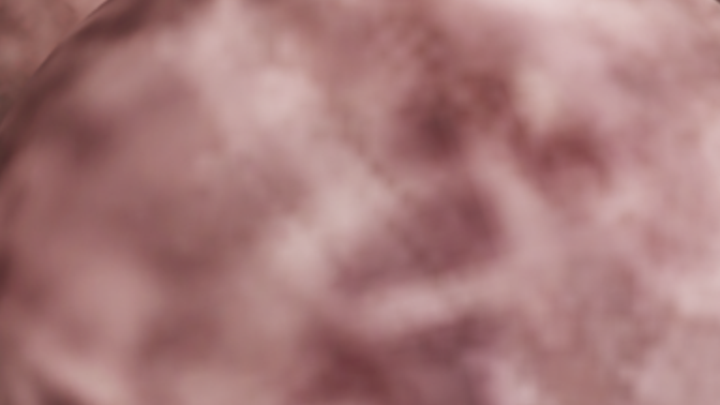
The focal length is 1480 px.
Prompt: please estimate depth for the spot at pixel <432, 297>
(a) 1.3 inches
(b) 2.2 inches
Response: b

Prompt: please estimate depth for the spot at pixel <12, 15>
(a) 3.7 inches
(b) 7.2 inches
Response: a

Prompt: please estimate depth for the spot at pixel <180, 79>
(a) 2.3 inches
(b) 6.8 inches
(c) 4.0 inches
Response: a

Prompt: please estimate depth for the spot at pixel <25, 404>
(a) 2.7 inches
(b) 0.5 inches
(c) 1.5 inches
(d) 0.8 inches
Response: a

Prompt: please estimate depth for the spot at pixel <651, 25>
(a) 1.6 inches
(b) 2.4 inches
(c) 1.1 inches
Response: b

Prompt: please estimate depth for the spot at pixel <68, 83>
(a) 22.3 inches
(b) 2.5 inches
(c) 5.2 inches
(d) 10.8 inches
Response: b

Prompt: What's the distance from my viewpoint to the spot at pixel <690, 83>?
(a) 4.8 inches
(b) 2.4 inches
(c) 0.6 inches
(d) 1.2 inches
Response: b

